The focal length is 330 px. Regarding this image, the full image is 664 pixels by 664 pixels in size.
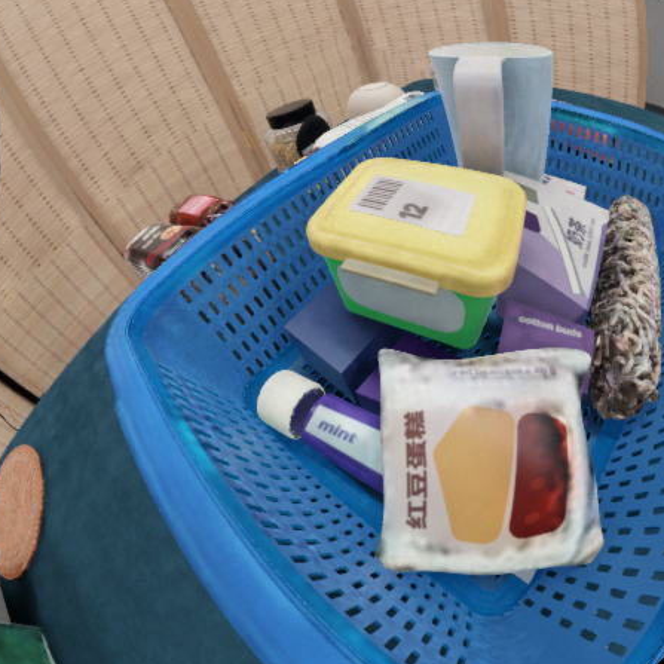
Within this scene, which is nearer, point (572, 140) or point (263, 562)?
point (263, 562)

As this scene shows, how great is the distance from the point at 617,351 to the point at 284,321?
0.190 m

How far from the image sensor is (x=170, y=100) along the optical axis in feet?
2.104

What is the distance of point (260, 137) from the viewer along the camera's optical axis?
870 mm

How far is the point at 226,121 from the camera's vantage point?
77.5cm

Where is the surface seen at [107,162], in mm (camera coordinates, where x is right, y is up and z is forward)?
(-547, 417, 612)

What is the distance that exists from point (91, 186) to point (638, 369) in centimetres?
95.7

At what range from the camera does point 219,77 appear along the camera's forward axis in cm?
68.8

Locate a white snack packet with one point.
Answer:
[502, 450]

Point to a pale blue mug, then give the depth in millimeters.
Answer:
(505,132), 152 millimeters

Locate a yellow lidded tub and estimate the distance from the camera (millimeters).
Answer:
(392, 269), 118 millimeters

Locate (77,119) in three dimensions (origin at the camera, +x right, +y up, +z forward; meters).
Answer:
(-0.590, 0.500, 0.503)

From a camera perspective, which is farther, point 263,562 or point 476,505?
point 476,505

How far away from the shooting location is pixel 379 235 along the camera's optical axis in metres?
0.123

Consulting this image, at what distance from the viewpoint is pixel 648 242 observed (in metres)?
0.136

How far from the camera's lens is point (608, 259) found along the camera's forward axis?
0.149 m

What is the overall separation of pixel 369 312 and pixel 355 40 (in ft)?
3.639

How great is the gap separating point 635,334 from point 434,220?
0.366ft

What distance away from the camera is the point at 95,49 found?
43.4cm

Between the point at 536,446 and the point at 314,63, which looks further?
the point at 314,63

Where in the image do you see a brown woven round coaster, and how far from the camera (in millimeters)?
[23, 476], 219 millimeters
